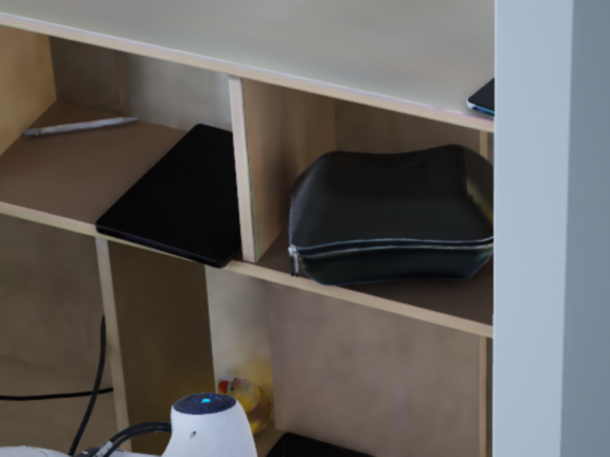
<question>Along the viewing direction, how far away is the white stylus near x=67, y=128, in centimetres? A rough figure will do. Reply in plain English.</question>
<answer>From the viewpoint of this photo, the white stylus near x=67, y=128 is 294 centimetres away.</answer>
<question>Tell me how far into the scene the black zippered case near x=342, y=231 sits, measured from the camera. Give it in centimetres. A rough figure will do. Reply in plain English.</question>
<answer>The distance between the lens and the black zippered case near x=342, y=231 is 259 centimetres.</answer>
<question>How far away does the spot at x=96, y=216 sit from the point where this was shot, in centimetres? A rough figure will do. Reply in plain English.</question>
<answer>The estimated depth of the spot at x=96, y=216 from the camera is 279 centimetres.</answer>
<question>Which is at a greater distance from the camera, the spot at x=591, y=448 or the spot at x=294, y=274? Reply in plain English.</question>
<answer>For the spot at x=591, y=448 versus the spot at x=294, y=274, the deeper object is the spot at x=294, y=274.</answer>
